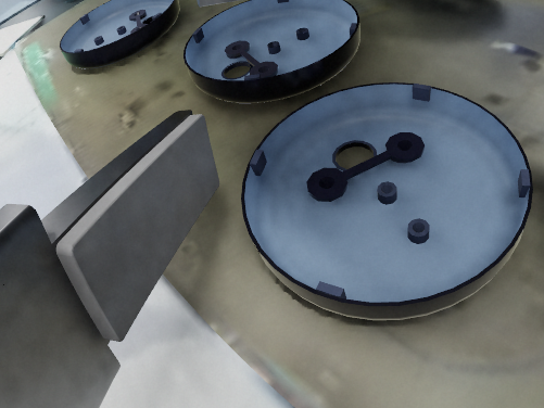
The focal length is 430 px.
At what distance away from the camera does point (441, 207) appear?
9.2cm

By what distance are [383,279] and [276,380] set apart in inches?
1.19

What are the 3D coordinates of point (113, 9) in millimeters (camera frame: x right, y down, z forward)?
(-96, -104, 216)

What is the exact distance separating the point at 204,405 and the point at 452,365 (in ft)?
0.17

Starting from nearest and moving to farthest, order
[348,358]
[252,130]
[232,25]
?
[348,358]
[252,130]
[232,25]

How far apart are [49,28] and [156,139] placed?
0.24 metres

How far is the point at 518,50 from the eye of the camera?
0.13 meters

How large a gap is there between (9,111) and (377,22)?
19.2 centimetres

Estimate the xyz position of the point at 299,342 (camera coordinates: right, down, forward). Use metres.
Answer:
(0.005, 0.028, 0.085)

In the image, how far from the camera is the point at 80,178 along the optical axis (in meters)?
0.15

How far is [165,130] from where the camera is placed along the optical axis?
0.08 m

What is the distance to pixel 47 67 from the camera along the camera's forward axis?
0.20 metres

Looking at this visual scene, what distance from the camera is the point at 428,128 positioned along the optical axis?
0.11m

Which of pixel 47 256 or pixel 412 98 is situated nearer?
pixel 47 256

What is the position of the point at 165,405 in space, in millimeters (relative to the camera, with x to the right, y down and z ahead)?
(-26, 45, 89)

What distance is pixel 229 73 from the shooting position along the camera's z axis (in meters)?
0.15

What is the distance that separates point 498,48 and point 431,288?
0.327ft

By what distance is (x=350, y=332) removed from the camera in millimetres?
83

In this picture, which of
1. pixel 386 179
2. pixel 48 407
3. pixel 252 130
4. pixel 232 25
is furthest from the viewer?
pixel 232 25

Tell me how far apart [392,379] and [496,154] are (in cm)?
6.0

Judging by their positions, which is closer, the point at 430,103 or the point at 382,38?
the point at 430,103

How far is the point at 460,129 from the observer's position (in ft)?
0.34

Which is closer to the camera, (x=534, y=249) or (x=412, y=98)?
(x=534, y=249)
